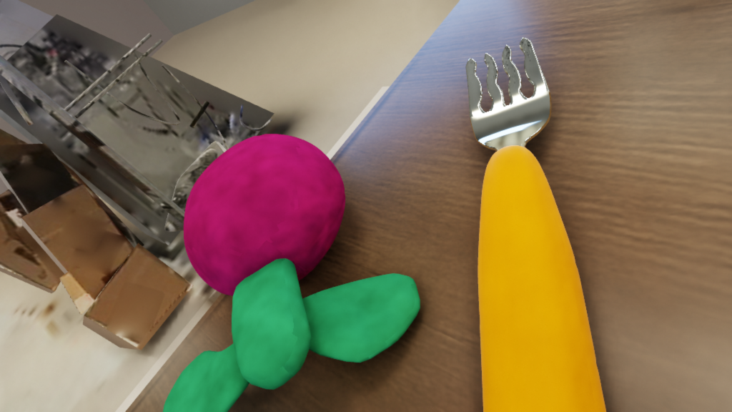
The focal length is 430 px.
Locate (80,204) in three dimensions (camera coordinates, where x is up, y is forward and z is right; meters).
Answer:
(0.005, 1.301, -0.862)

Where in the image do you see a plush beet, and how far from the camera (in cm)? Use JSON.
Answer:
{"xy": [264, 199], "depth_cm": 12.7}

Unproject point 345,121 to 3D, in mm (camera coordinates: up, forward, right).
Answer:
(335, 1704, -81)

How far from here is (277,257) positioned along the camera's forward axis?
12.5 centimetres

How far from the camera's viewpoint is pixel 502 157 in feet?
0.376

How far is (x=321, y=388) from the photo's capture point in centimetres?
12.0

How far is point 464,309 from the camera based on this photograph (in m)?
0.113

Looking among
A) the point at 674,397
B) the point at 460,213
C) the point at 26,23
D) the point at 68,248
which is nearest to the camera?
the point at 674,397

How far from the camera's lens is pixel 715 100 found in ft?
0.379

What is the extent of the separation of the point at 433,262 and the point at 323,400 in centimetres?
4.9

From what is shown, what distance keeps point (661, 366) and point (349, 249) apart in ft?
0.307

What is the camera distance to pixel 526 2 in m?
0.199

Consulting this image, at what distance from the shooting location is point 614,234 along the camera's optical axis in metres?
0.106

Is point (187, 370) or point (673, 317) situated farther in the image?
point (187, 370)

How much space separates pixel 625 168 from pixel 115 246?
1.536m

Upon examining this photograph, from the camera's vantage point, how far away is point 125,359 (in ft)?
4.631

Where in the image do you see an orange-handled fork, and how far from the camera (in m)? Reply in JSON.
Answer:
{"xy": [554, 355], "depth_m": 0.078}

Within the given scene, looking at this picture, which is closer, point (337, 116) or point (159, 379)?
point (159, 379)

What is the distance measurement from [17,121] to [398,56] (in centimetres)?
138.8
